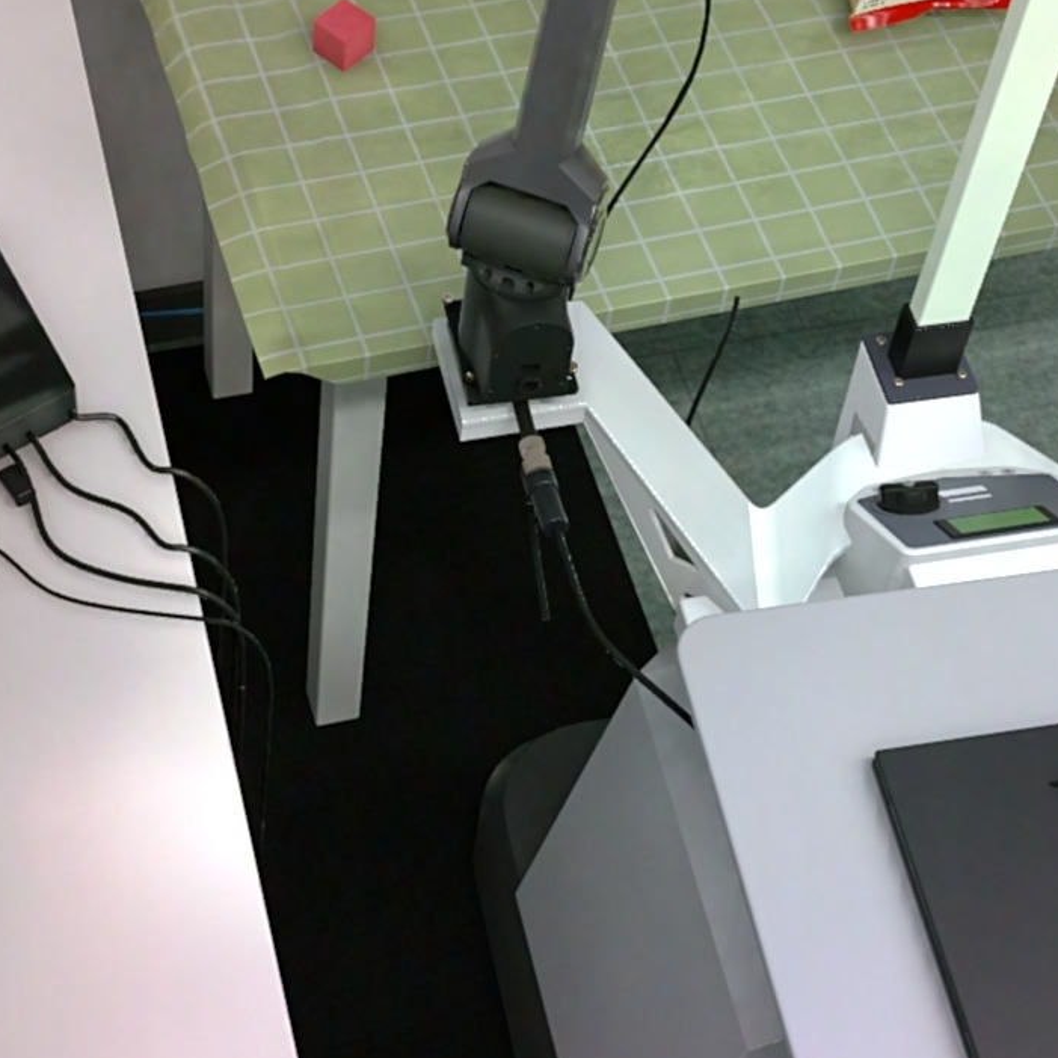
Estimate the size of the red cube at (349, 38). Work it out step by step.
True span ≈ 5.3 cm
Opposite edges: (317, 16), (370, 52)
Span in pixels = √((370 - 317)² + (52 - 16)²) = 64 px
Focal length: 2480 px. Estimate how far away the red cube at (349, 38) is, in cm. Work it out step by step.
Distance = focal length · true span / span in pixels = 2480 · 5.3 / 64 = 205.4 cm
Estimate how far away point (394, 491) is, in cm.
264.5
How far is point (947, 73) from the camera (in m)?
2.077
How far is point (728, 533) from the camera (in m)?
1.798
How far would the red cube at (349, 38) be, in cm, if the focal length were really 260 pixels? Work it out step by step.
Distance = focal length · true span / span in pixels = 260 · 5.3 / 64 = 21.5 cm
